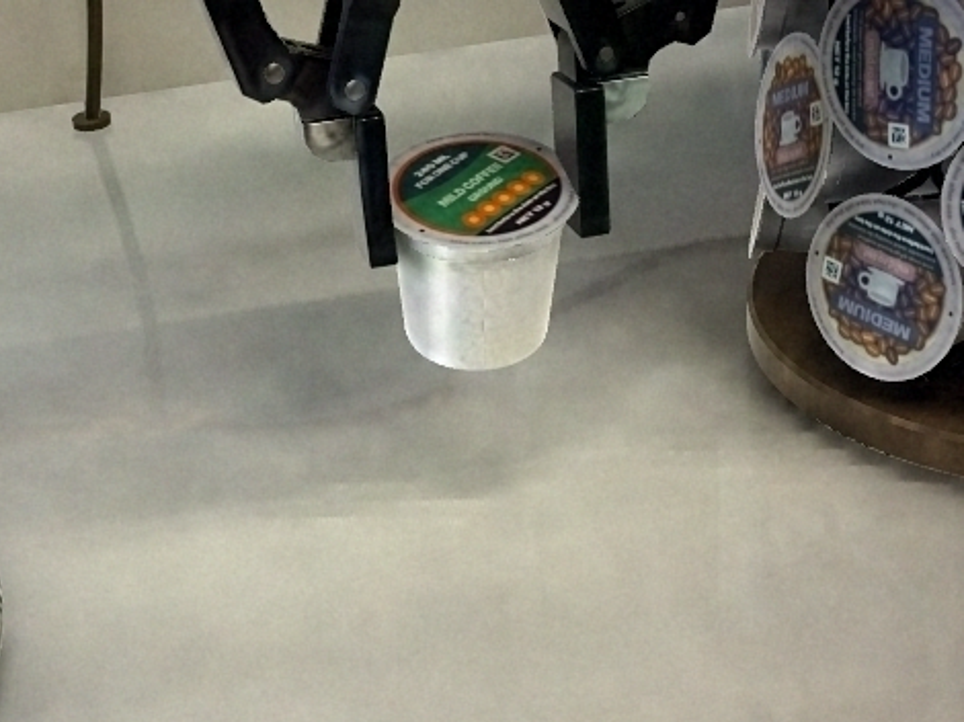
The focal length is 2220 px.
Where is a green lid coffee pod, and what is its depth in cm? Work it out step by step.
Location: (485, 286)
Edge pixels: (478, 131), (499, 369)
Span in the image = √((499 - 478)² + (369 - 131)²) = 239 px
True span ≈ 6.0 cm
Distance from the camera = focal length · true span / span in the image = 2220 · 6.0 / 239 = 55.7 cm
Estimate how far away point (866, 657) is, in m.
0.532
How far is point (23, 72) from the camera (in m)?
0.907
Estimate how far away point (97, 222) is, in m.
0.806
